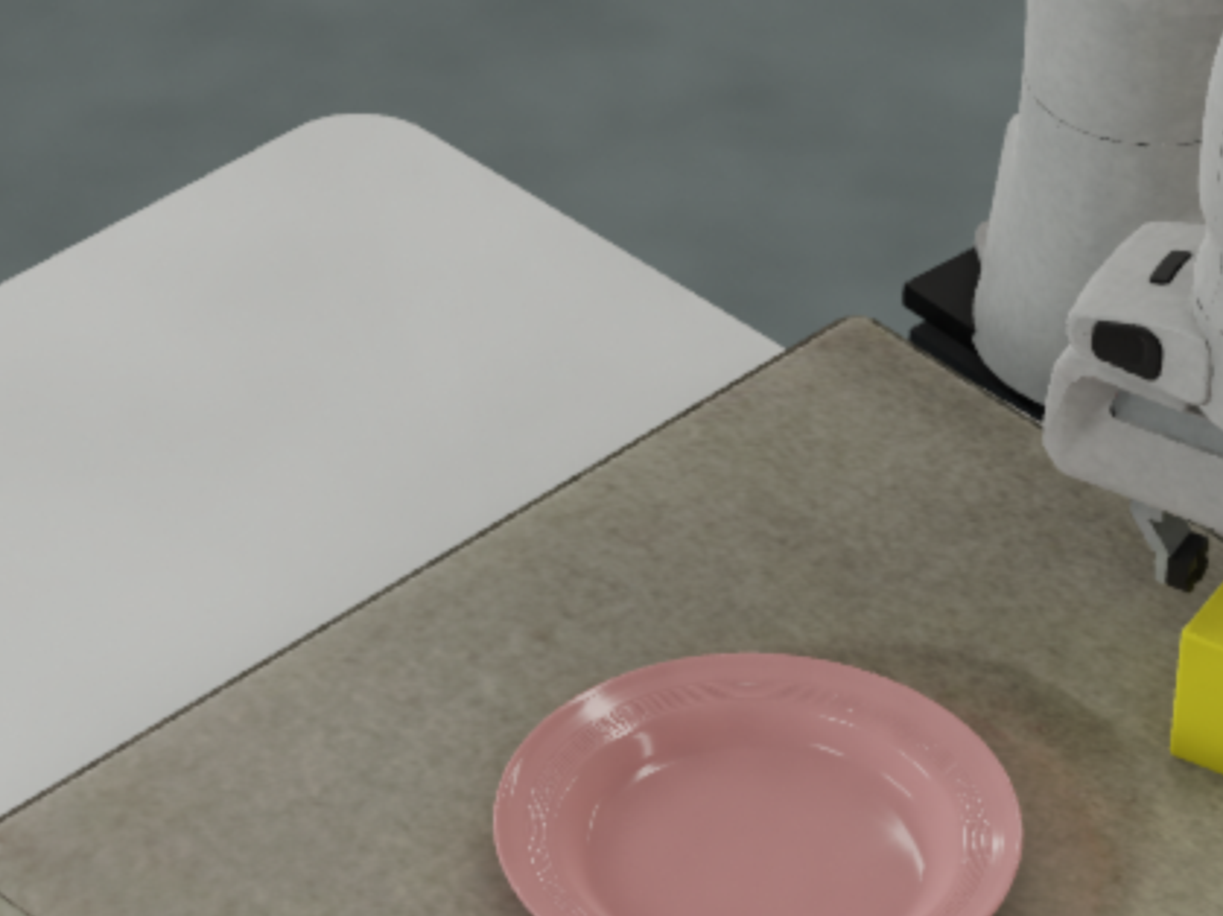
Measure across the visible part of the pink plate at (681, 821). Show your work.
Real span ~ 19.9 cm
Edges: (493, 828), (1021, 828)
Span in the image = 1021 - 493 = 528 px
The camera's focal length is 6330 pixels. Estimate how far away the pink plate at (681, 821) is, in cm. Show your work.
Distance = focal length * real span / span in the image = 6330 * 19.9 / 528 = 238.6 cm
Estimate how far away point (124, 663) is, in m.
2.559
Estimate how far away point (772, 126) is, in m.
4.133
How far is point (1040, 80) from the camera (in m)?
2.749
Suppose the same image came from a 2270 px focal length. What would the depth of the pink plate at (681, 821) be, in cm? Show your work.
Distance = focal length * real span / span in the image = 2270 * 19.9 / 528 = 85.6 cm
